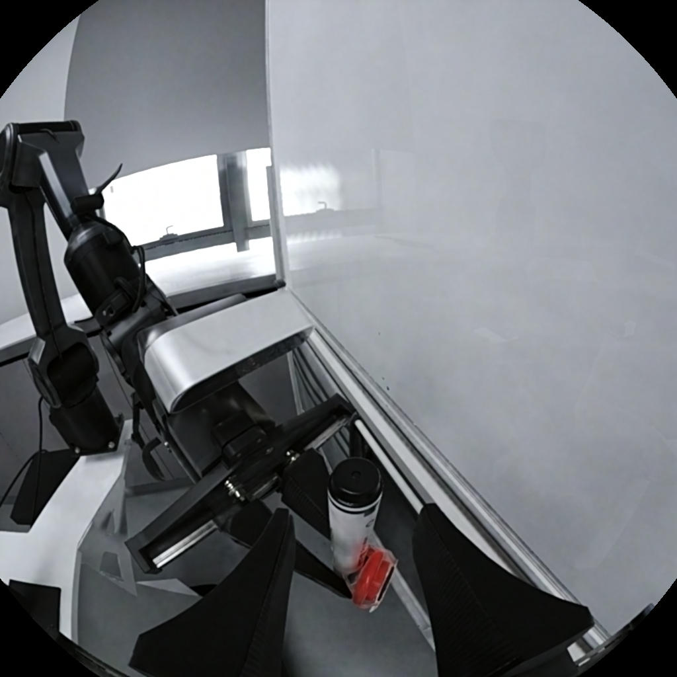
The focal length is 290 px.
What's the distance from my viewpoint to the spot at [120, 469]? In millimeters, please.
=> ~299mm
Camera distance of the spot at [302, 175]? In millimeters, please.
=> ~390mm
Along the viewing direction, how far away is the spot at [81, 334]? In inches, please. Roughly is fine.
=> ~11in
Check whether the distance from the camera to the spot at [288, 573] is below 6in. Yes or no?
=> yes
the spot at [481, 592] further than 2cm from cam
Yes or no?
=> yes
